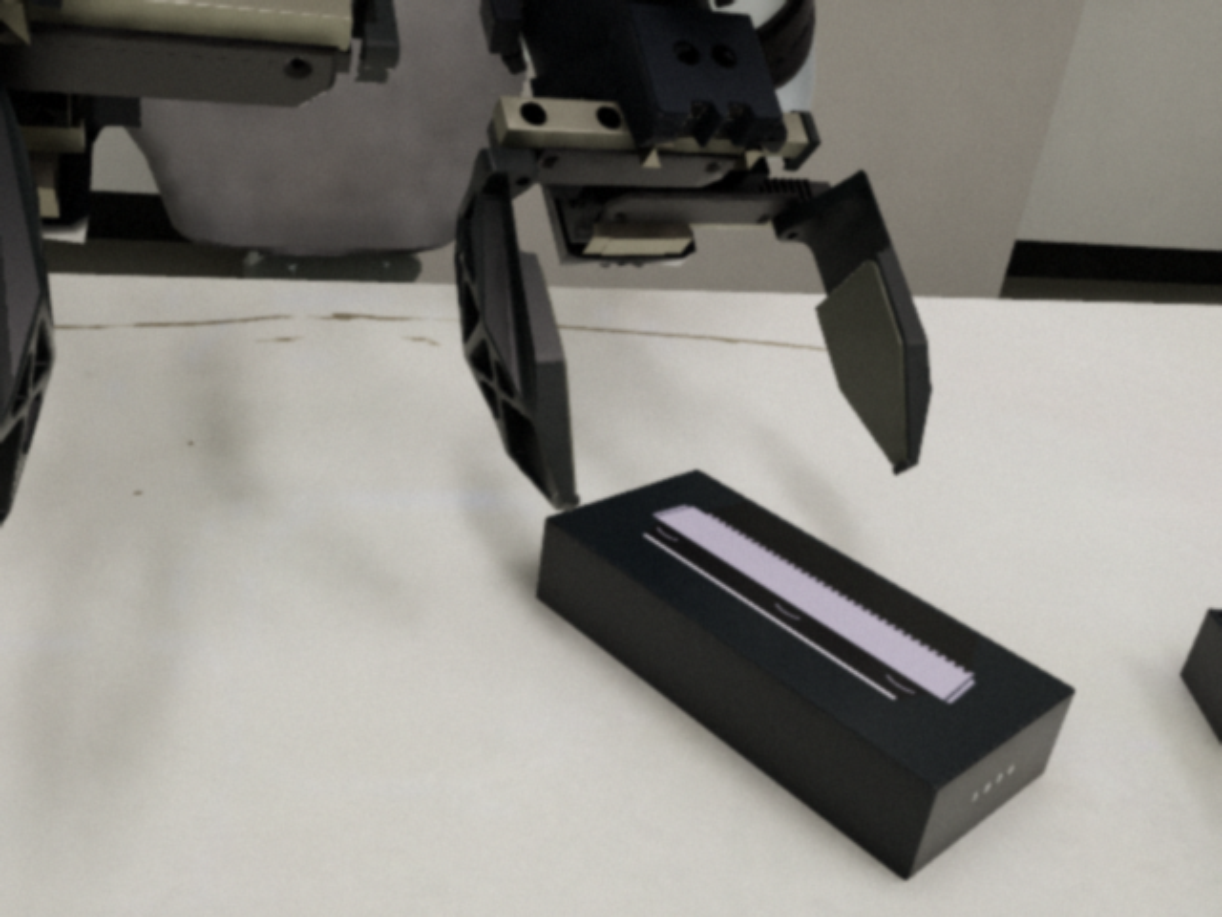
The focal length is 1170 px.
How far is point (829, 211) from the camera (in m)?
0.306
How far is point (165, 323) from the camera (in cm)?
41.1
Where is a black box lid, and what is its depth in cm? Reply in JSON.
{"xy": [907, 723], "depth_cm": 22.6}
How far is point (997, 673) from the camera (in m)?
0.245
